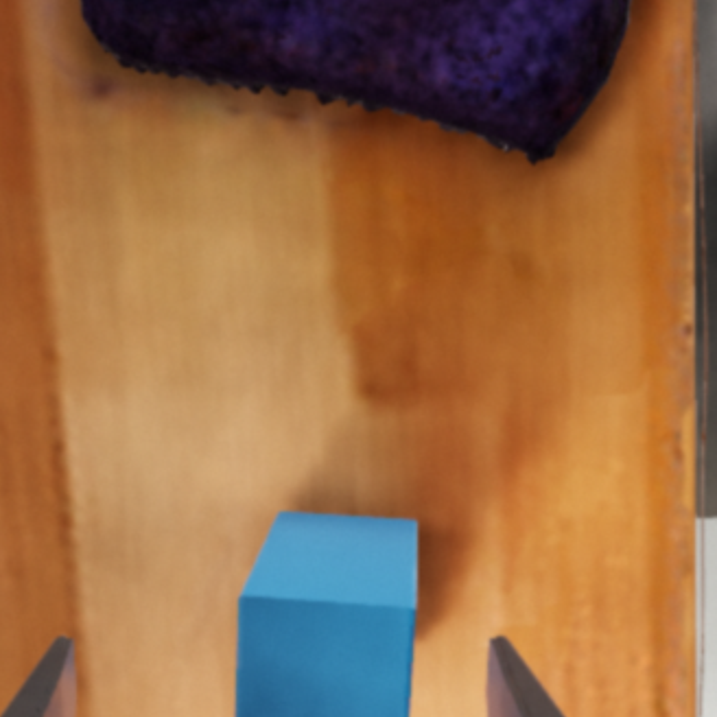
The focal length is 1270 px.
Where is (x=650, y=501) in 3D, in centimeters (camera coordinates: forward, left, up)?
(26.6, -6.0, -3.0)

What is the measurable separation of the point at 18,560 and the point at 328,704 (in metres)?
0.095

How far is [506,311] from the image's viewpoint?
0.263 m

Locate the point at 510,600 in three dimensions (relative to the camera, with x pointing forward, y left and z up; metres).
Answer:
(0.271, -0.032, -0.052)

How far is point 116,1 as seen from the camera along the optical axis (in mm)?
247

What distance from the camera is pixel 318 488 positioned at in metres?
0.270

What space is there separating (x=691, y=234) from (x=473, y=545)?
77 millimetres

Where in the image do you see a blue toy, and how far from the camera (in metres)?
(337,582), 0.222 metres

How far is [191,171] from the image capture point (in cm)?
26.3

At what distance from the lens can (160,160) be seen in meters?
0.263

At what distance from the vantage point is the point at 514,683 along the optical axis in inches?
7.76

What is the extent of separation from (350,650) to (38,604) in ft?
0.312

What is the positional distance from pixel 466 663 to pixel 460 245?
89 millimetres

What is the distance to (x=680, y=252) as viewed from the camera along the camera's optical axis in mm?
260

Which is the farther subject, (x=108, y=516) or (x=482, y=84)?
(x=108, y=516)

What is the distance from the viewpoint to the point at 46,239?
0.266 metres

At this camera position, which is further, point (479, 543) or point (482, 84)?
point (479, 543)
